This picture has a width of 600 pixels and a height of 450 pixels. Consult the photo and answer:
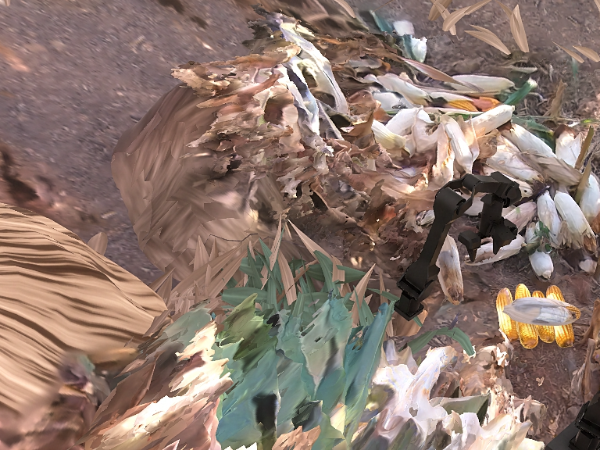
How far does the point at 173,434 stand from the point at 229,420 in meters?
0.27

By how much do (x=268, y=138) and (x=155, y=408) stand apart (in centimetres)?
130.6

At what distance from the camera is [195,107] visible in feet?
11.75

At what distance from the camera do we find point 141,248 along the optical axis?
3.56 m

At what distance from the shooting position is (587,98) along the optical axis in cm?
405.2

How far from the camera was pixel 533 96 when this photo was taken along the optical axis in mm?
4119

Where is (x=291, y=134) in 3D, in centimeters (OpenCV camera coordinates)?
(-2.7, -26.9, 344.3)

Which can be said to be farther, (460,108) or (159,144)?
(460,108)

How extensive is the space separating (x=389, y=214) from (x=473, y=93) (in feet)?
2.56

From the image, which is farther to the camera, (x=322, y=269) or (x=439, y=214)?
(x=322, y=269)

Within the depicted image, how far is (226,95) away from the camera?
3398mm

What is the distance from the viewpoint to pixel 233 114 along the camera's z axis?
3.46 meters

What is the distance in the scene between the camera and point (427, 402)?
2.67 metres

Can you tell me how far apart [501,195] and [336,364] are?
33.54 inches

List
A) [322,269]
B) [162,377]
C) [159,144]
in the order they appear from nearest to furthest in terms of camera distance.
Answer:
[162,377] → [322,269] → [159,144]

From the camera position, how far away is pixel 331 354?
8.856 ft

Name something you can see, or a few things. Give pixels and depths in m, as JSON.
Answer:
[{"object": "unshucked ear", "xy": [530, 140], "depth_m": 3.800}, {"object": "pale corn husks", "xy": [453, 431], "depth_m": 2.650}, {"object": "green leaves", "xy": [277, 276], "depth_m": 3.385}]

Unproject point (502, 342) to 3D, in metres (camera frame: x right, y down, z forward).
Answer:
(0.573, 0.332, 3.273)
